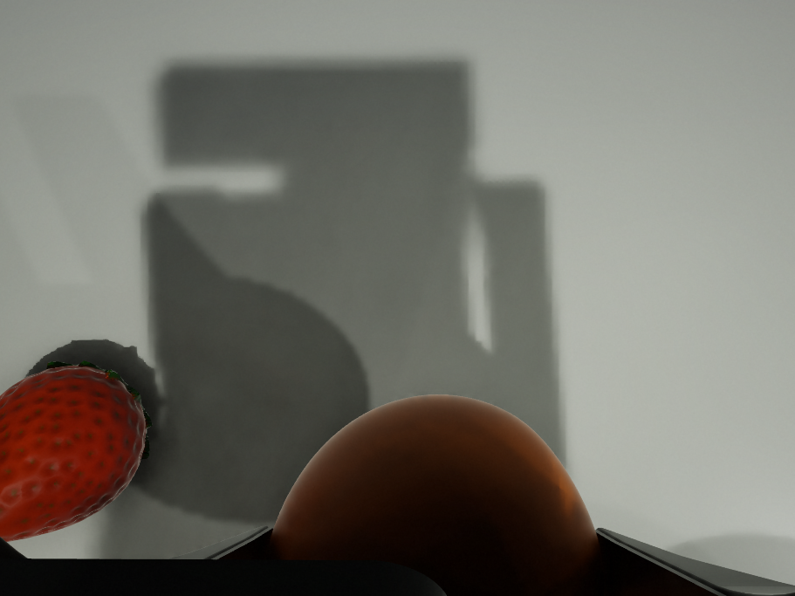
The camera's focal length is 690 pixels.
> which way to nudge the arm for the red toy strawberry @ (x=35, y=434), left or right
Left.
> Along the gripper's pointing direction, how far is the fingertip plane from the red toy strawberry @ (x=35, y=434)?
Approximately 0.024 meters.
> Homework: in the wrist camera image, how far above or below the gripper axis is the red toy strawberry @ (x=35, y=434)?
Around 0.008 meters up, I think.
